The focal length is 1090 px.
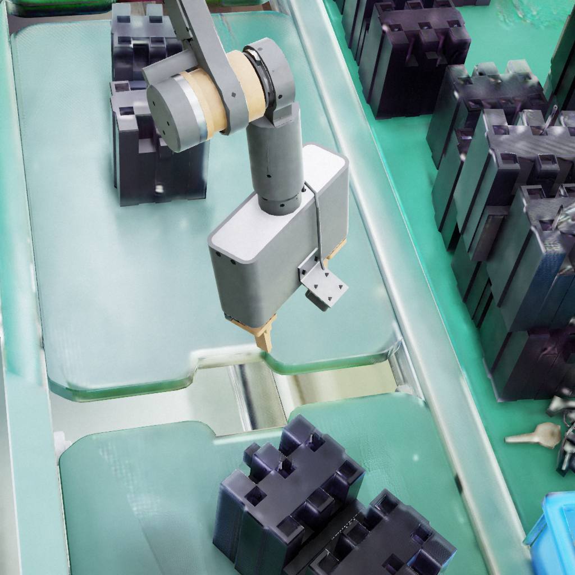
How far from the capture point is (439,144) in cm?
137.6

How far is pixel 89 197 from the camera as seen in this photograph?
131.2 cm

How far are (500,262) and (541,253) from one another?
0.102 m

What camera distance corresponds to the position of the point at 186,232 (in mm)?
1295

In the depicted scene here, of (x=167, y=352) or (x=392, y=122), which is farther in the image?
(x=392, y=122)

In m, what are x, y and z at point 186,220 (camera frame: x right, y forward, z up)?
(-0.121, 1.306, 0.080)

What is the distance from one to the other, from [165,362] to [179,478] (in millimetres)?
141

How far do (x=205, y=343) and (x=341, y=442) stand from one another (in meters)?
0.189

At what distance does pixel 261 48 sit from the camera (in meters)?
0.769

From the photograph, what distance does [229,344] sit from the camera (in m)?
1.202

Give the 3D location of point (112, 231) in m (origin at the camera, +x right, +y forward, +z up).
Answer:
(-0.207, 1.283, 0.066)

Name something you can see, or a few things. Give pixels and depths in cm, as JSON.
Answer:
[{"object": "slotted block", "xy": [300, 489], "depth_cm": 96.2}]

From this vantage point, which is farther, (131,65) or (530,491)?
(131,65)

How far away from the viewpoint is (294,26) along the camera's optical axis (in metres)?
1.552

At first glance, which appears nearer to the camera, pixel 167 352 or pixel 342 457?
pixel 342 457

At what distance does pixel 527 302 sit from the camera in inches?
41.27

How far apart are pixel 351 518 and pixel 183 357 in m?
0.283

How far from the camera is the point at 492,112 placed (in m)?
1.091
